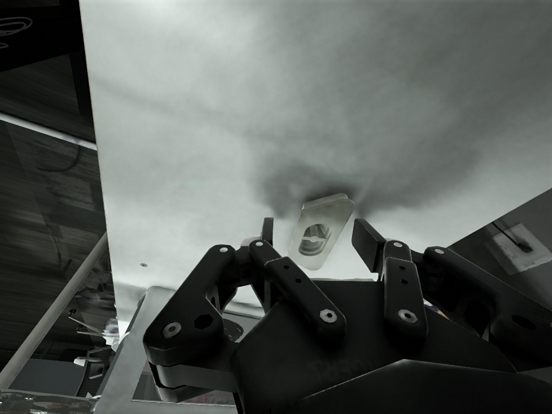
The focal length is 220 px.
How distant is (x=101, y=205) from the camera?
1371mm

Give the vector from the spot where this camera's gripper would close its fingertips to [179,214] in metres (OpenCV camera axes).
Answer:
(-0.109, -0.009, 0.013)

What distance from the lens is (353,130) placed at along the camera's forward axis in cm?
12.9

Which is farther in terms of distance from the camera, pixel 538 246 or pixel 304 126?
pixel 538 246

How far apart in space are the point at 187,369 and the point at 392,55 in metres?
0.151

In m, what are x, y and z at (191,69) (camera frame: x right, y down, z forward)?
(-0.043, -0.069, 0.109)

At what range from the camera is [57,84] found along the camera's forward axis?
0.886 metres

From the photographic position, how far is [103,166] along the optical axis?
0.150 m

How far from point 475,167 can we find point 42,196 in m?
1.958

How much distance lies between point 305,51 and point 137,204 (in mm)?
162

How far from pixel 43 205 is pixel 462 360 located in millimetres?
2022

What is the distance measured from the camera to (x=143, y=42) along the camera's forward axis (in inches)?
3.99

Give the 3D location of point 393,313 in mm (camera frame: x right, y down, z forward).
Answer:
(38, 34, 70)

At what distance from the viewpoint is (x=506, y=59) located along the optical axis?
10.3 centimetres

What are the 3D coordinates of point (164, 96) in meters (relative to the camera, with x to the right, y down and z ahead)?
(-0.061, -0.060, 0.118)

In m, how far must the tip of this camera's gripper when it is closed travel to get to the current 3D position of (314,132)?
0.072

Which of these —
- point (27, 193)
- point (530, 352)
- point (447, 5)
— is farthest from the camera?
point (27, 193)

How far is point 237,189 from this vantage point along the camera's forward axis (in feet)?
0.533

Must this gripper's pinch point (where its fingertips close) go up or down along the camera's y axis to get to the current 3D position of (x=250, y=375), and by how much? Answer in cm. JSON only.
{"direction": "down", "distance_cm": 3.0}

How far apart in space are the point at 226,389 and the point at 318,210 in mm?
111

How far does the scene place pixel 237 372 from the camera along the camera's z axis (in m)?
0.062

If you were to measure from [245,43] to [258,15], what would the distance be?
12 millimetres

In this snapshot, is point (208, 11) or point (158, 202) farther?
point (158, 202)

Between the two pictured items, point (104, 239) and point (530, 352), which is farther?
point (104, 239)

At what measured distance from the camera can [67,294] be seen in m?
0.649

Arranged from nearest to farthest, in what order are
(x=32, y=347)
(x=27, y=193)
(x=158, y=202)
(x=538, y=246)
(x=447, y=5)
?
(x=447, y=5) < (x=158, y=202) < (x=32, y=347) < (x=538, y=246) < (x=27, y=193)

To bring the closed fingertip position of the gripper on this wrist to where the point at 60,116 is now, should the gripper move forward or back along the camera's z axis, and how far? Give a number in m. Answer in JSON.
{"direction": "forward", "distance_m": 0.810}
